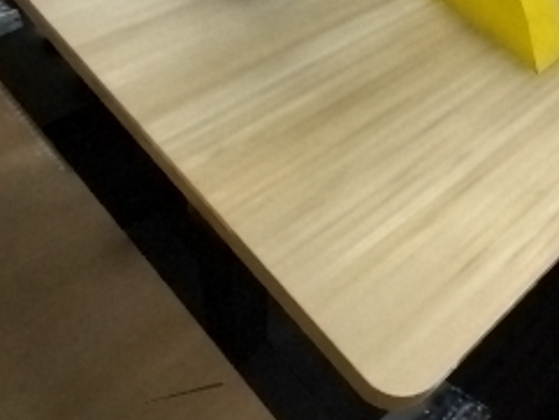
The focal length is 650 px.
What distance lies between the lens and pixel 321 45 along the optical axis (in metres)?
0.339

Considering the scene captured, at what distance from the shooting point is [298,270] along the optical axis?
0.279 meters

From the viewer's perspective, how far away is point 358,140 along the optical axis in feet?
1.018

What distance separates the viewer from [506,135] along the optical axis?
1.023 ft

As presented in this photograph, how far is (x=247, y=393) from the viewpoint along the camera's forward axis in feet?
1.564

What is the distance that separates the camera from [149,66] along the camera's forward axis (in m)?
0.330

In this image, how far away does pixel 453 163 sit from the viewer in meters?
0.304

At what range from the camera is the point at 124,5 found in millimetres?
349

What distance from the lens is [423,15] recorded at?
1.157 feet
